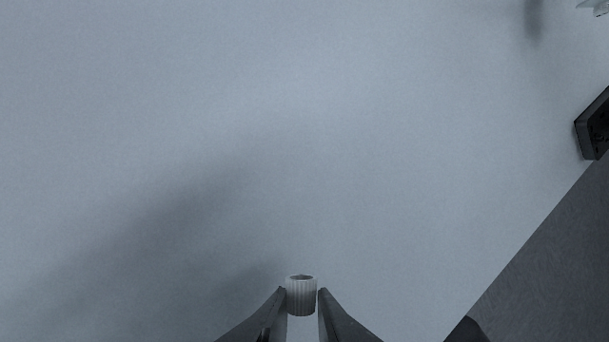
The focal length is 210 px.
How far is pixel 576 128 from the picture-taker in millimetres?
303

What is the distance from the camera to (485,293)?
1.437 metres

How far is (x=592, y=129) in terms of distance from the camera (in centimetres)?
30.0

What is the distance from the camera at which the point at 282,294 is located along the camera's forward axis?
9.3cm

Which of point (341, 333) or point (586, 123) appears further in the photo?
point (586, 123)

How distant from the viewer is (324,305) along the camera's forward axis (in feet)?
0.265

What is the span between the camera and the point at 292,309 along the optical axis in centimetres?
10.0

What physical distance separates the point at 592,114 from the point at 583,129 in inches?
0.95

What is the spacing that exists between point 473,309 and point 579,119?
1.663 m

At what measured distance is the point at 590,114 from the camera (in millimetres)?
299

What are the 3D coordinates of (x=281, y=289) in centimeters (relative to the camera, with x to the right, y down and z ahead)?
(-1.2, 5.9, 10.4)

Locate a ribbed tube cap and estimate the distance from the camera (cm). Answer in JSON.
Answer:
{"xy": [303, 291], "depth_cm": 10.0}

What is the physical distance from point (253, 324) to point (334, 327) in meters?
0.025

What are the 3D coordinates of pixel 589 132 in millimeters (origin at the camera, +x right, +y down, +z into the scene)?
(404, -55, 297)

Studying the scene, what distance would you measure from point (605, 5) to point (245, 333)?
0.421m

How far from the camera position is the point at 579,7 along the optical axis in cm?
22.6

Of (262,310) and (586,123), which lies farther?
(586,123)
